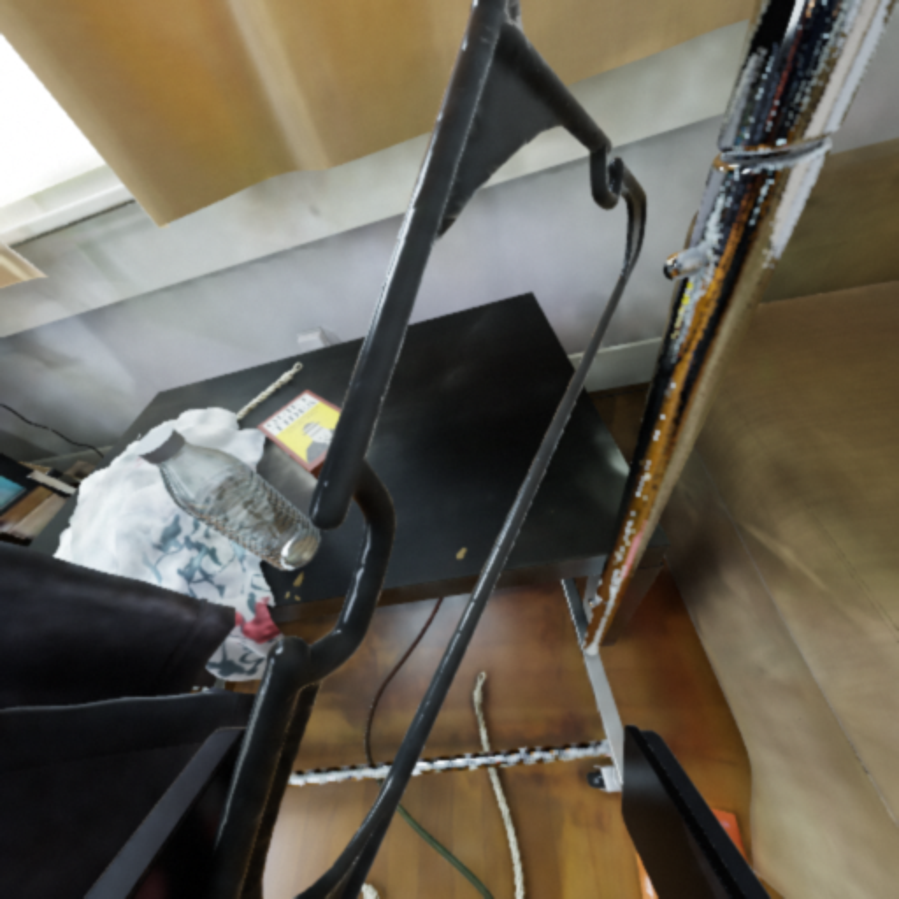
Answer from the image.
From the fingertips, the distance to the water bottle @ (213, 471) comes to 0.28 m.
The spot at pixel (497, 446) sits 0.36 m from the gripper's fingertips.
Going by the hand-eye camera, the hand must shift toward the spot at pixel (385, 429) up.
